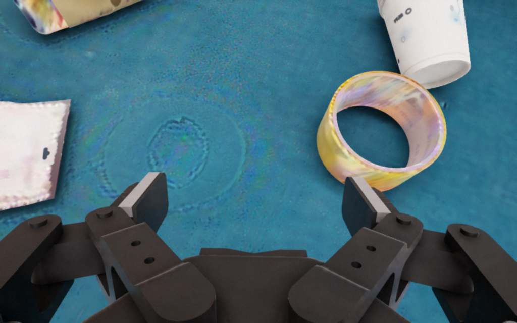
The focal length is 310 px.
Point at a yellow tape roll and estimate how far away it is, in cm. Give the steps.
Location: (424, 140)
Edge pixels: (323, 163), (432, 95)
Apparent span = sqrt((432 - 323)^2 + (163 - 95)^2) = 128 px
Physical span ≈ 10.0 cm
Distance = focal length * physical span / apparent span = 310 * 10.0 / 128 = 24.2 cm
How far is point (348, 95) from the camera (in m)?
0.27
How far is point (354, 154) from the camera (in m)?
0.23
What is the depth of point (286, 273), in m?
0.08
